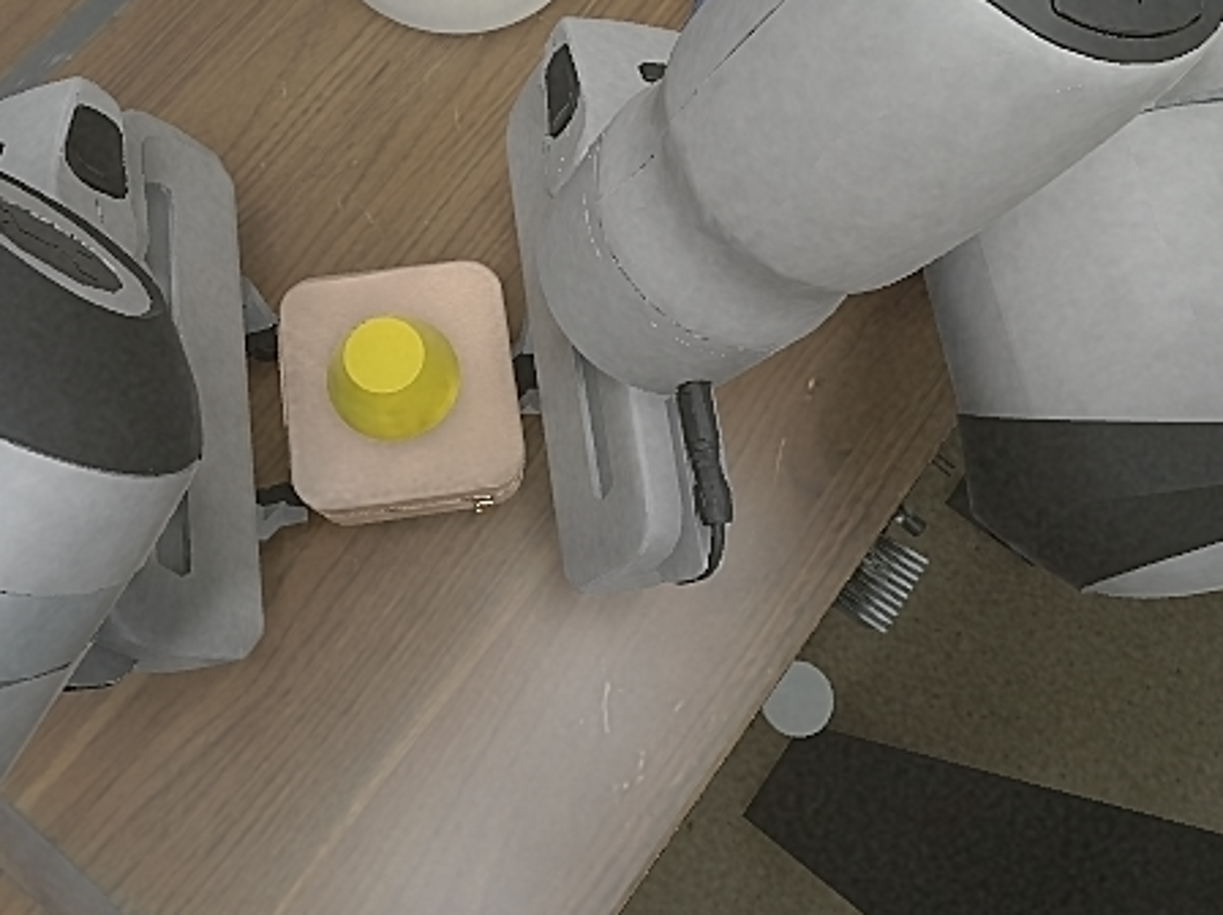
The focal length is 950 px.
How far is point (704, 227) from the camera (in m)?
0.237
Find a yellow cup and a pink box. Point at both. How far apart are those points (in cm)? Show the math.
Yellow cup: at (399, 358), depth ≈ 36.2 cm
Pink box: at (483, 467), depth ≈ 38.5 cm
Difference in the image plane ≈ 5.2 cm
Depth difference = 38.5 - 36.2 = 2.3 cm
Straight-line distance = √(difference in the image plane² + depth difference²) = √(5.2² + 2.3²) = 5.7 cm
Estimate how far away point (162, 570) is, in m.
0.307
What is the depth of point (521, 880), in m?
0.392
